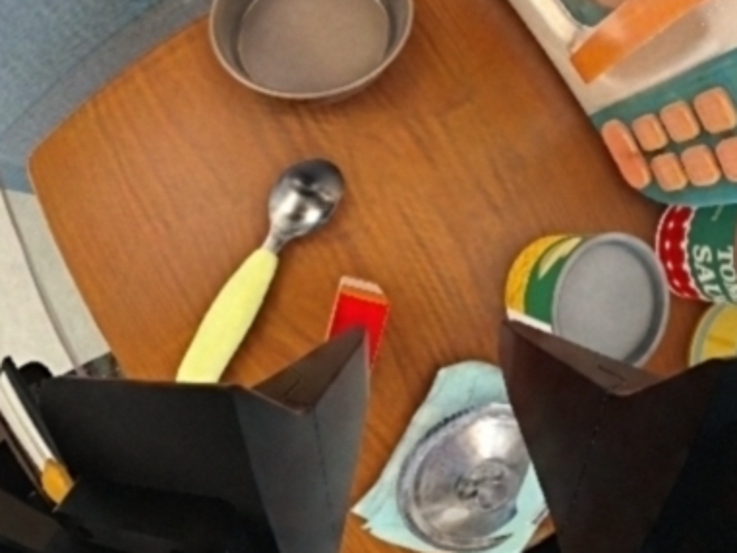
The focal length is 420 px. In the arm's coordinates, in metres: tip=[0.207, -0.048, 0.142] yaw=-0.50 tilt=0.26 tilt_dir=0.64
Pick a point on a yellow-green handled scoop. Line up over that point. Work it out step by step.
Yellow-green handled scoop: at (310, 186)
Where the gripper would land: (394, 296)
Error right in the image: about -0.038 m
Error up in the image: about 0.053 m
Image right, in the arm's axes = (cos(yaw), sin(yaw)) = (cos(-0.50), sin(-0.50)) = (0.878, -0.479)
Image up, in the arm's axes = (-sin(yaw), cos(yaw)) = (0.479, 0.878)
Move = error right * image right + error up * image up = -0.038 * (0.878, -0.479) + 0.053 * (0.479, 0.878) = (-0.008, 0.065) m
Goal = tip + move = (0.207, -0.048) + (-0.008, 0.065) = (0.199, 0.017) m
Distance to move = sqrt((-0.008)^2 + 0.065^2) = 0.065 m
Lined up already (within 0.02 m)? 0.065 >= 0.02, so no
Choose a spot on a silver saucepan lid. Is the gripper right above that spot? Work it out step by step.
Silver saucepan lid: at (449, 466)
Where the gripper would land: (394, 296)
Error right in the image: about 0.025 m
Error up in the image: about -0.090 m
Image right, in the arm's axes = (cos(yaw), sin(yaw)) = (cos(-0.50), sin(-0.50)) = (0.878, -0.479)
Image up, in the arm's axes = (-sin(yaw), cos(yaw)) = (0.479, 0.878)
Move = error right * image right + error up * image up = 0.025 * (0.878, -0.479) + (-0.090) * (0.479, 0.878) = (-0.021, -0.091) m
Goal = tip + move = (0.207, -0.048) + (-0.021, -0.091) = (0.186, -0.139) m
Distance to move = sqrt((-0.021)^2 + (-0.091)^2) = 0.093 m
Lined up (within 0.02 m)? 0.093 >= 0.02, so no
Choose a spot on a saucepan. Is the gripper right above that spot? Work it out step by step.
Saucepan: at (281, 41)
Where the gripper would land: (394, 296)
Error right in the image: about -0.054 m
Error up in the image: about 0.137 m
Image right, in the arm's axes = (cos(yaw), sin(yaw)) = (cos(-0.50), sin(-0.50)) = (0.878, -0.479)
Image up, in the arm's axes = (-sin(yaw), cos(yaw)) = (0.479, 0.878)
Move = error right * image right + error up * image up = -0.054 * (0.878, -0.479) + 0.137 * (0.479, 0.878) = (0.018, 0.146) m
Goal = tip + move = (0.207, -0.048) + (0.018, 0.146) = (0.225, 0.098) m
Distance to move = sqrt(0.018^2 + 0.146^2) = 0.147 m
Lined up (within 0.02 m)? 0.147 >= 0.02, so no
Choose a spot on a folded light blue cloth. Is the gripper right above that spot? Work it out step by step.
Folded light blue cloth: at (488, 383)
Where the gripper would land: (394, 296)
Error right in the image: about 0.048 m
Error up in the image: about -0.048 m
Image right, in the arm's axes = (cos(yaw), sin(yaw)) = (cos(-0.50), sin(-0.50)) = (0.878, -0.479)
Image up, in the arm's axes = (-sin(yaw), cos(yaw)) = (0.479, 0.878)
Move = error right * image right + error up * image up = 0.048 * (0.878, -0.479) + (-0.048) * (0.479, 0.878) = (0.019, -0.065) m
Goal = tip + move = (0.207, -0.048) + (0.019, -0.065) = (0.226, -0.113) m
Distance to move = sqrt(0.019^2 + (-0.065)^2) = 0.068 m
Lined up (within 0.02 m)? 0.068 >= 0.02, so no
